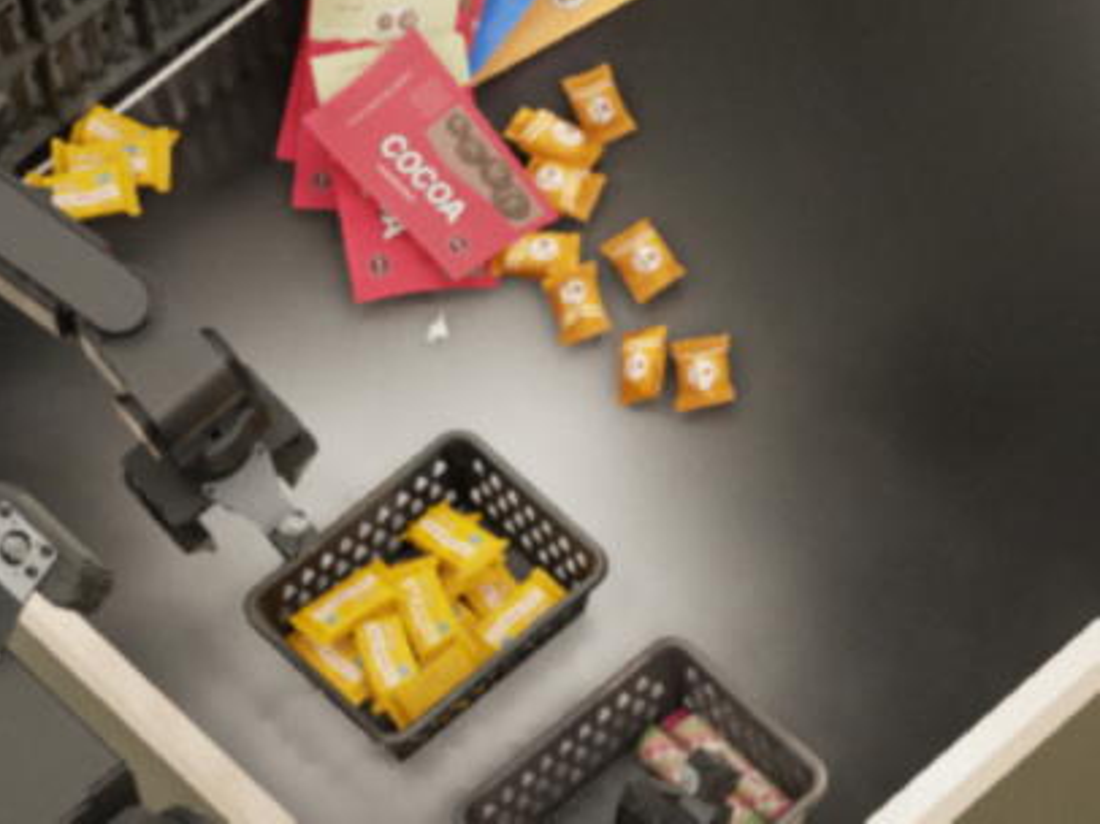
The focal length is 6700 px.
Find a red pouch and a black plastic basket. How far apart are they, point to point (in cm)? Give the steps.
Red pouch: pixel (424, 109), depth ≈ 455.4 cm
Black plastic basket: pixel (269, 627), depth ≈ 433.4 cm
Offset across the image ≈ 35.3 cm
Depth offset = 455.4 - 433.4 = 22.0 cm
Straight-line distance = sqrt(offset across the image^2 + depth offset^2) = sqrt(35.3^2 + 22.0^2) = 41.6 cm
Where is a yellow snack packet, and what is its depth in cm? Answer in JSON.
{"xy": [467, 559], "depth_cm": 437.3}
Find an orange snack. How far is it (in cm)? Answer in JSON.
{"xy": [708, 386], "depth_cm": 444.9}
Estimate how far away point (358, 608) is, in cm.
436.8
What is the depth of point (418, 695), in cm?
433.2
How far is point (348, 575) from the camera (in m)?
4.398
